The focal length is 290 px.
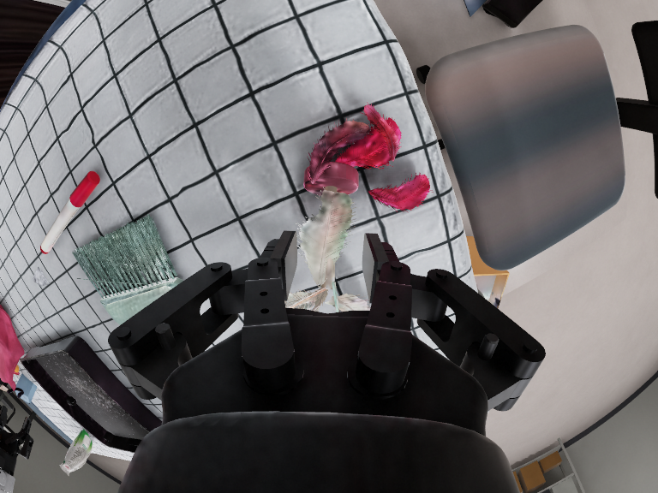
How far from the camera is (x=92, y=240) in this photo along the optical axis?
205 millimetres

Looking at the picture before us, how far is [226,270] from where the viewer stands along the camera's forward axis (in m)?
0.108

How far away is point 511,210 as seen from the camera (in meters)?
0.442

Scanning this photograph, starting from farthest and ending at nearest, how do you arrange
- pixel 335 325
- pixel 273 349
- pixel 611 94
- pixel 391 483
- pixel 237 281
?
pixel 611 94 → pixel 237 281 → pixel 335 325 → pixel 273 349 → pixel 391 483

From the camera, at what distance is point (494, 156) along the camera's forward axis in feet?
1.319

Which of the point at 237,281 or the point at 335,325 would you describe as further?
the point at 237,281

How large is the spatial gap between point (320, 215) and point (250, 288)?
0.087 m

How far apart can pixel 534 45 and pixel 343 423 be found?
0.579 m

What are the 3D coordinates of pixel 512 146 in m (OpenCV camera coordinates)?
(0.310, -0.169, 0.393)

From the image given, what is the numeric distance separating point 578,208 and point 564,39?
13.50 inches

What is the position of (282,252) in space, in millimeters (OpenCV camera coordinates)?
(-21, 3, 126)

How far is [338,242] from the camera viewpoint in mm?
174

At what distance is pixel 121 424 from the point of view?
0.378m

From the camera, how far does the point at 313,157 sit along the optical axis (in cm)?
15.9

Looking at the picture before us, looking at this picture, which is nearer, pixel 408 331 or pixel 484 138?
pixel 408 331

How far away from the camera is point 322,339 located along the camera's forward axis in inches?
3.00

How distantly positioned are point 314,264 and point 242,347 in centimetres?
11.2
